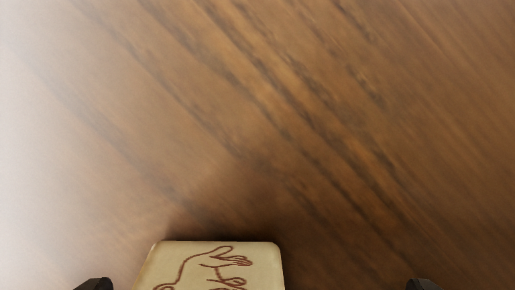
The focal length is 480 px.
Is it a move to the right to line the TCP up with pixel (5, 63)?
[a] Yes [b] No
[b] No
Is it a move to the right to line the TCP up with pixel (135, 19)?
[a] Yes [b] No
[b] No
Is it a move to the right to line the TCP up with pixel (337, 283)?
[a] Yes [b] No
[a] Yes
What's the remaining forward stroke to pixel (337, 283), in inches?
0.6 in.
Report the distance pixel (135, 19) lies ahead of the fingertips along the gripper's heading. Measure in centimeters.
2.7 cm.
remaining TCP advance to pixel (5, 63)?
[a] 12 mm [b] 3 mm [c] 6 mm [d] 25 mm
[d] 25 mm
